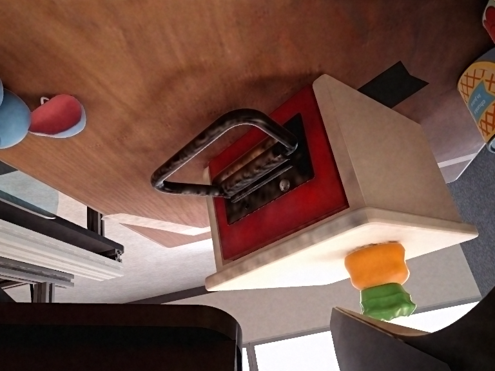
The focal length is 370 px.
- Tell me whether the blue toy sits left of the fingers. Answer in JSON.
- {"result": true}
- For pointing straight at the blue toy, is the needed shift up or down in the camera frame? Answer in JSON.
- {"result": "up"}
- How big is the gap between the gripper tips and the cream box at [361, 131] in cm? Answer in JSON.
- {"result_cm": 13.0}
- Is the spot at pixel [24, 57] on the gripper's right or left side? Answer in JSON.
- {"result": "left"}
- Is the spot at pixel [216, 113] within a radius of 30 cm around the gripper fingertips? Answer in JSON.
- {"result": true}
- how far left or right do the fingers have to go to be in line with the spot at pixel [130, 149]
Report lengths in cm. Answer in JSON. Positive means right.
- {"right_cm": -8.7}
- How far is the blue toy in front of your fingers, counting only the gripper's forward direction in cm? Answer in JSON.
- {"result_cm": 9.0}
